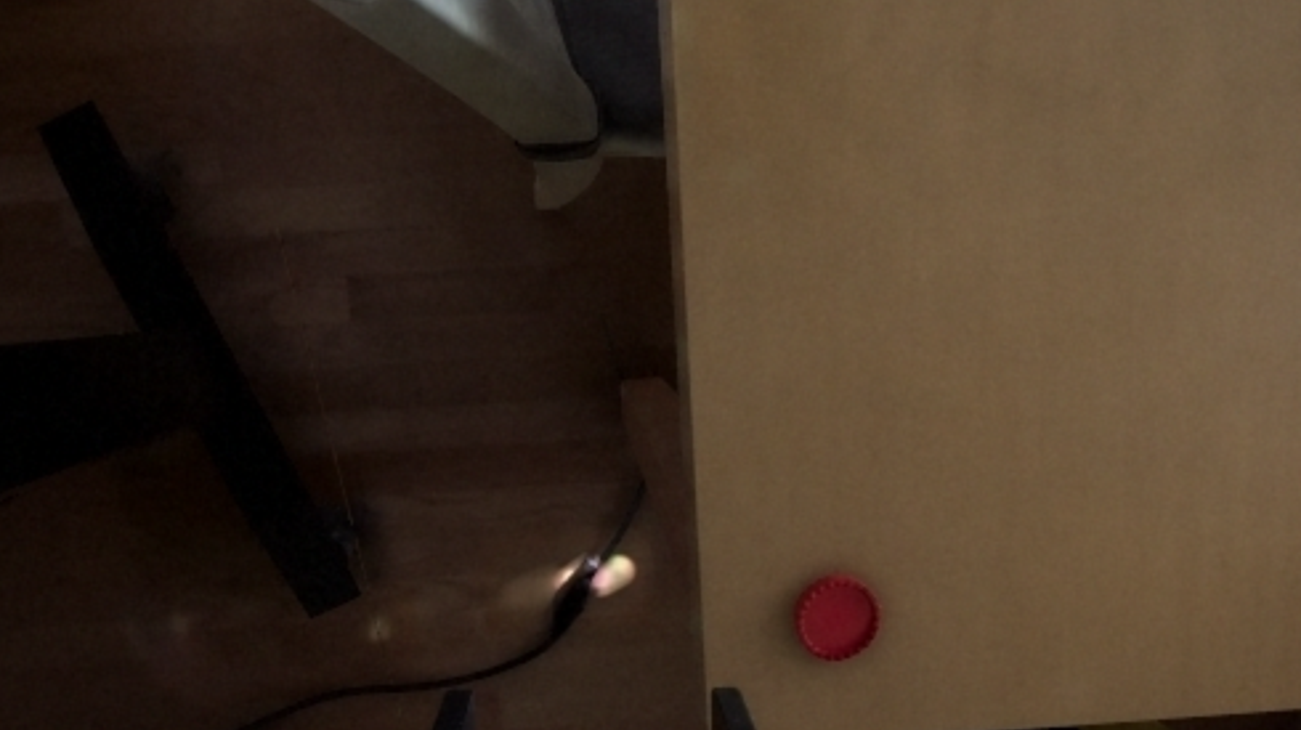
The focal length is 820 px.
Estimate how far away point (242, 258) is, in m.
1.021
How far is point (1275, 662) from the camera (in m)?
0.325
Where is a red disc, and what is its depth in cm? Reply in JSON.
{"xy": [848, 606], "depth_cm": 31.4}
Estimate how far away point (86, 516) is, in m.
1.064
